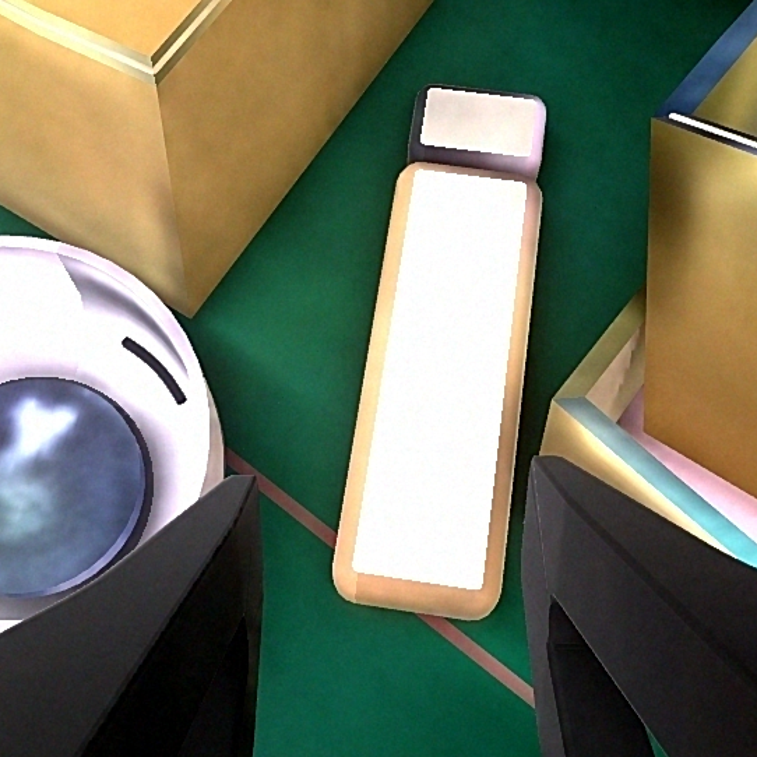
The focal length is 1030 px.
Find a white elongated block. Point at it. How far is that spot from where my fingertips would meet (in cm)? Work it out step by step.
Where the fingertips would meet: at (391, 520), depth ≈ 10.4 cm
White elongated block: at (450, 544), depth ≈ 15.0 cm
Forward = object depth - fingertip depth = 15.0 - 10.4 = 4.6 cm
Right of the fingertips ≈ 1.0 cm
Down from the fingertips ≈ 0.9 cm
Straight-line distance = √(forward² + right² + down²) = √(4.6² + 1.0² + 0.9²) = 4.8 cm
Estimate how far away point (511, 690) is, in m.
0.153
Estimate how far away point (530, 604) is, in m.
0.099
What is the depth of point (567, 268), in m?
0.179
